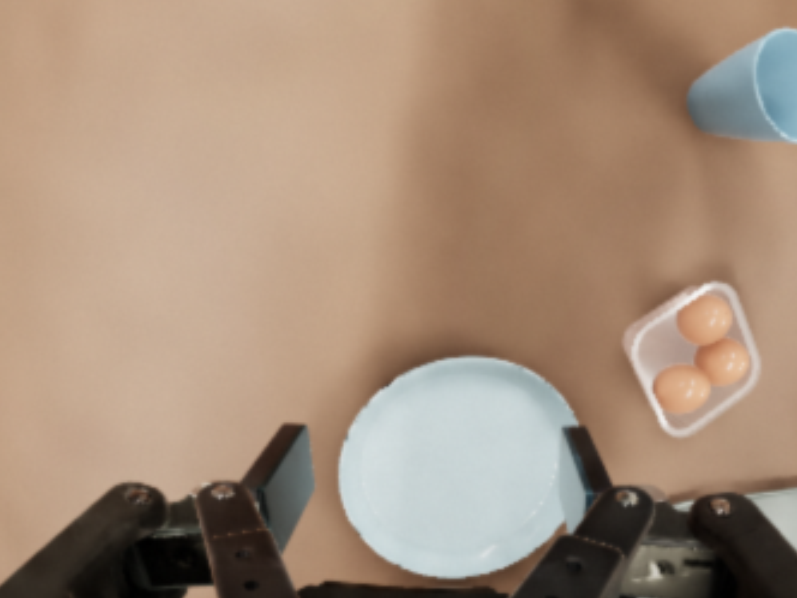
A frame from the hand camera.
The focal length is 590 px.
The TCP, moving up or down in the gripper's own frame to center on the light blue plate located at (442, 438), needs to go 12.0 cm down.
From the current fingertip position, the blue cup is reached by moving 24.9 cm right, 14.5 cm up and 27.1 cm forward.
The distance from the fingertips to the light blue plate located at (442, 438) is 27.8 cm.
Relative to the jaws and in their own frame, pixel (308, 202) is 10.7 cm left, 5.6 cm up and 25.3 cm forward.
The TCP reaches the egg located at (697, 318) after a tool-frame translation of 17.9 cm right, 2.9 cm down and 25.9 cm forward.
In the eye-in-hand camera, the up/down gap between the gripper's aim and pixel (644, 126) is 11.5 cm up.
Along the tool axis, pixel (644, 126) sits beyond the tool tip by 30.4 cm.
